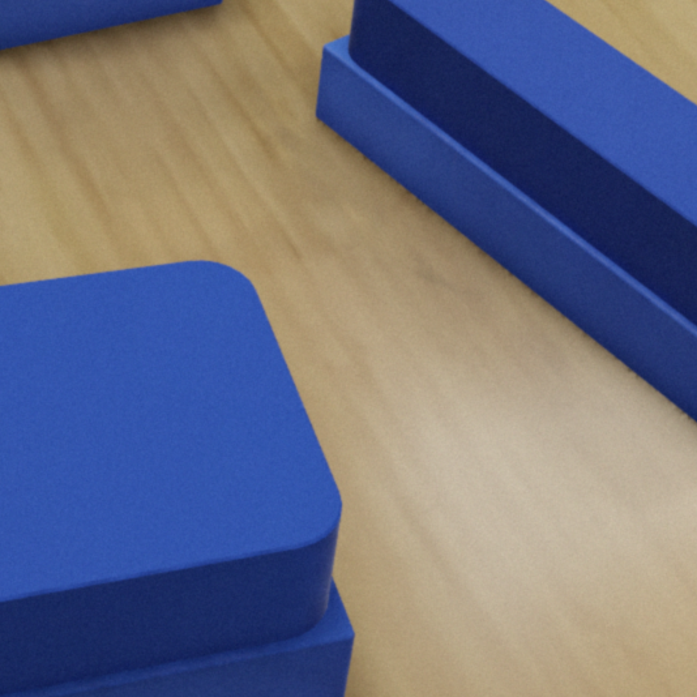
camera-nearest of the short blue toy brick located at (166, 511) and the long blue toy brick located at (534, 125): the short blue toy brick
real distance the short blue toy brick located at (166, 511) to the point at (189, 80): 18.8 cm
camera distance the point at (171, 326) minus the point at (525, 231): -9.7 cm
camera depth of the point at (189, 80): 43.9 cm
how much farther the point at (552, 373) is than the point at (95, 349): 9.2 cm
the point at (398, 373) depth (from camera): 37.9 cm
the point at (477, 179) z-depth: 39.8 cm
